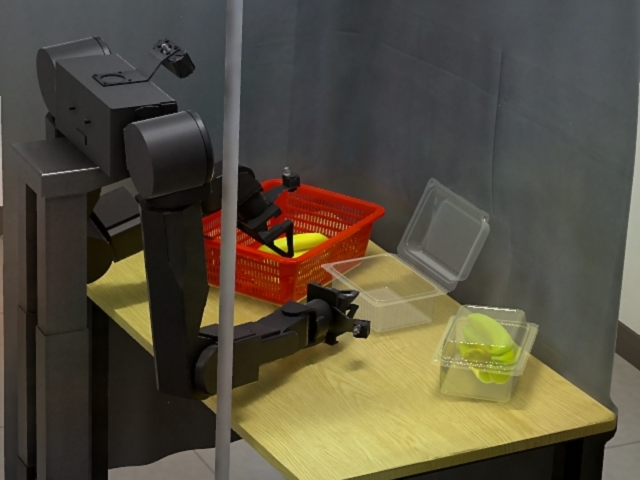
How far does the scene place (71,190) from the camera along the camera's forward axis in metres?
3.874

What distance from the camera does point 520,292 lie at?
4.378 m

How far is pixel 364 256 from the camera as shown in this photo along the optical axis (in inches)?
182.40

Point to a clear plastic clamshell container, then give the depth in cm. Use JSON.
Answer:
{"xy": [478, 360], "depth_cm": 408.7}

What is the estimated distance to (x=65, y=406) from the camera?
402.4cm

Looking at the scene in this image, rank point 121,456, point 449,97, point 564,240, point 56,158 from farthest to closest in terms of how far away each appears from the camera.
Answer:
point 121,456, point 449,97, point 564,240, point 56,158

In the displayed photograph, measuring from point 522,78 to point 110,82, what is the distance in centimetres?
78.6

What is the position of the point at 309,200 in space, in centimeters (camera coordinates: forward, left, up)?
(469.1, 2.0, 7.6)

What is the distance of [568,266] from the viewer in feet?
13.830

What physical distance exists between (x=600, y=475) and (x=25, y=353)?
99.8 cm

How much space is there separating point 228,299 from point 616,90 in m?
0.857

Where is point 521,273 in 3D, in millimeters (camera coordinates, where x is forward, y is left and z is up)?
(4377, -363, -60)

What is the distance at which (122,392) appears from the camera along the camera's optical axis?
483.1 centimetres

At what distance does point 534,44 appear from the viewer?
13.882ft

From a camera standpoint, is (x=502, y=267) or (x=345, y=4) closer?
(x=502, y=267)

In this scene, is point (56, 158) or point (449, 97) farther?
point (449, 97)

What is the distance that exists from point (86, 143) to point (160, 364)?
37.6 centimetres

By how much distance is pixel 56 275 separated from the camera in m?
3.930
